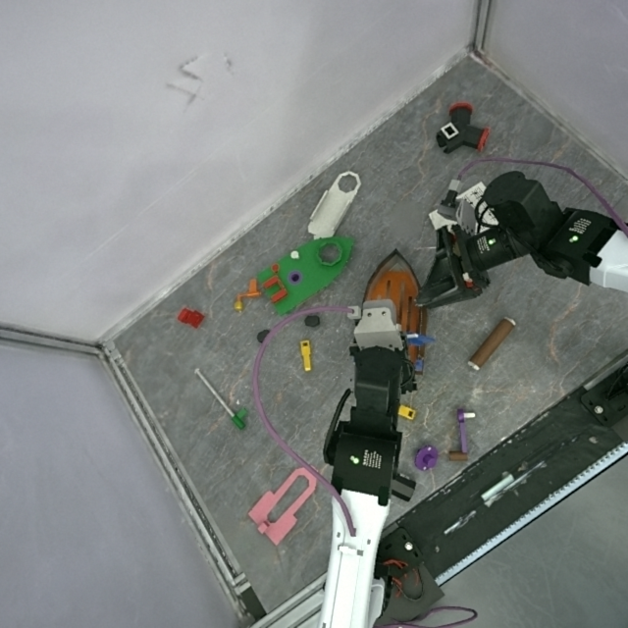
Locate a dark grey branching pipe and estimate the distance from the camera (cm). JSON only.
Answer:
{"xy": [455, 132], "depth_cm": 94.7}

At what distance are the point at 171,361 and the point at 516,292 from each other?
0.781 meters

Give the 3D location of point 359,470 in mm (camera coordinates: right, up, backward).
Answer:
(51, -176, -503)

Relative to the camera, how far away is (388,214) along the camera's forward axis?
100.7 centimetres

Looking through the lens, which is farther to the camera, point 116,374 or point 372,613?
point 116,374

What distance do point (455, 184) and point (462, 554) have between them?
66.8 cm

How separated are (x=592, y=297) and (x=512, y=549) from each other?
50.2cm

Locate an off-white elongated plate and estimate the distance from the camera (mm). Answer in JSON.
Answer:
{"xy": [325, 225], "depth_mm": 1033}

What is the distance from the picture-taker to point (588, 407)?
2.723 ft

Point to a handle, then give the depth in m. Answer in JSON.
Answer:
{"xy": [487, 347], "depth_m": 0.876}

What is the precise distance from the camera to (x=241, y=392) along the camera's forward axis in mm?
1001

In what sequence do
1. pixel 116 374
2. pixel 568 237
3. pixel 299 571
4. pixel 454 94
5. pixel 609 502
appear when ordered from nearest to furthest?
pixel 568 237 → pixel 609 502 → pixel 299 571 → pixel 454 94 → pixel 116 374

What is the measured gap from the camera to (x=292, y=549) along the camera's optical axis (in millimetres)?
909

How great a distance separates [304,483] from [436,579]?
0.993 ft

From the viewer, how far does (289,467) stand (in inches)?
37.14

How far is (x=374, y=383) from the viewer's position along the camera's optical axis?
50.8 cm

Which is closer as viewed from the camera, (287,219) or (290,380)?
(290,380)

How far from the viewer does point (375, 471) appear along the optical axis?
1.639ft

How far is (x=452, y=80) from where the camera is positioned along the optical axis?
103.7 cm

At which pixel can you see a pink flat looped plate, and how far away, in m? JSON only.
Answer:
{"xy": [274, 529], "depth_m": 0.922}

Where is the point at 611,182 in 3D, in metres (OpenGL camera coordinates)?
(0.608, 0.269, -0.912)

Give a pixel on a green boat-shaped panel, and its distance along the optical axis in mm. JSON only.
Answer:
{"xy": [299, 259], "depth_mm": 988}
